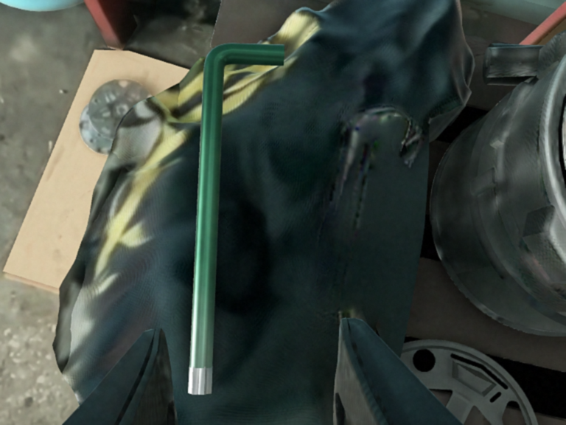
> Which way, and how far, should the hand shift sideways to be centered on the grey round plate located at (470, 384)? Use a full sentence.
The off-center distance of the grey round plate located at (470, 384) from the gripper centerline is 10.0 cm to the right.
> Which way, and how far, should the hand shift sideways to be centered on the green hex key? Use a full sentence.
The off-center distance of the green hex key from the gripper centerline is 0.4 cm to the right.
> Which way, and how far, should the hand shift sideways to be centered on the spot at pixel (191, 224)? Use a full sentence.
The off-center distance of the spot at pixel (191, 224) from the gripper centerline is 2.2 cm to the left.
> Which way, and how far, should the hand shift sideways to be centered on the spot at pixel (351, 242)? Use a full sentence.
The off-center distance of the spot at pixel (351, 242) from the gripper centerline is 4.1 cm to the right.
> Which way, and how far, should the hand shift sideways to be centered on the spot at pixel (393, 255)? Use a full sentence.
The off-center distance of the spot at pixel (393, 255) from the gripper centerline is 5.8 cm to the right.
> Give the along-axis distance from the fingertip plane to the green hex key. Use a full sentence.
The approach depth from the fingertips to the green hex key is about 15.1 cm.
> For this image, determine the depth of the grey round plate located at (470, 384). Use a full sentence.
The distance from the camera to the grey round plate located at (470, 384) is 26.3 cm.
> Measured only along the gripper's pointing direction, how far away from the fingertips is the spot at pixel (393, 255)? Use a full sentence.
The spot at pixel (393, 255) lies ahead of the gripper tips, along the gripper axis, by 11.0 cm.
